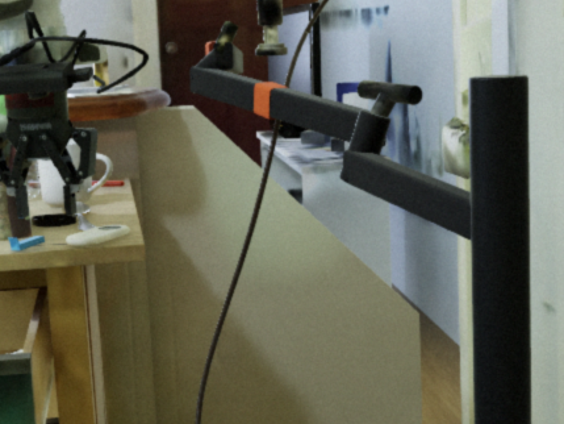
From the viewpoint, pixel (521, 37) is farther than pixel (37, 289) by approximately 0.65 meters.
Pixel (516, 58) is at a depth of 2.34 meters.
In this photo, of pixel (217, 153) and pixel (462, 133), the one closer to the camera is pixel (217, 153).
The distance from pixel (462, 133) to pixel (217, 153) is 0.70 meters.
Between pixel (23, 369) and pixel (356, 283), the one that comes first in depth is pixel (23, 369).
